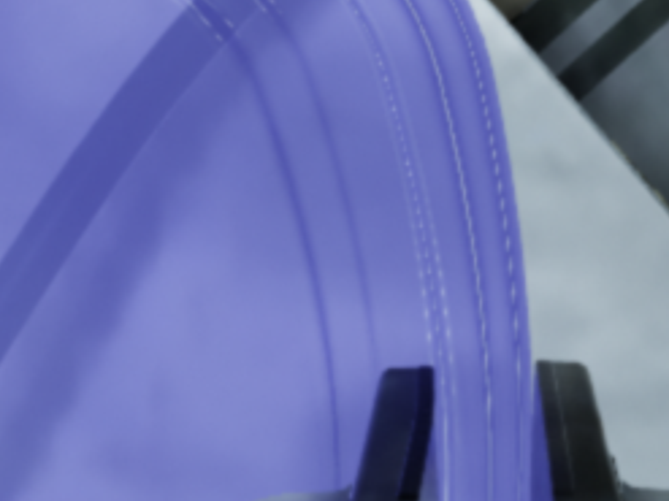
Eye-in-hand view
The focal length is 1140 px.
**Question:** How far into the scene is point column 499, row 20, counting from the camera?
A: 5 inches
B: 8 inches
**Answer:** B: 8 inches

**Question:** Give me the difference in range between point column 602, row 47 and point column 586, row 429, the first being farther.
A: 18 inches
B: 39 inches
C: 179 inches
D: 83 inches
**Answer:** B: 39 inches

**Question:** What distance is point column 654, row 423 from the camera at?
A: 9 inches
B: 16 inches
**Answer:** A: 9 inches

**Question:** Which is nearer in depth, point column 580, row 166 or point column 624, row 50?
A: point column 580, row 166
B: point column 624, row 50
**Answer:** A: point column 580, row 166

